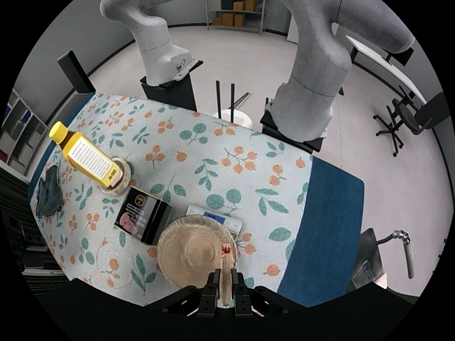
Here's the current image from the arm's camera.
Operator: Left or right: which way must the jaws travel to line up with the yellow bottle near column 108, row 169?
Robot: left
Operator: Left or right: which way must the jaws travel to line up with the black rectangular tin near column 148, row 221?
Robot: left
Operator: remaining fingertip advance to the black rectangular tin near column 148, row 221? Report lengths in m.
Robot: 0.069 m
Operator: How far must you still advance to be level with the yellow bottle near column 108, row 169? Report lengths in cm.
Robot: 8.7 cm
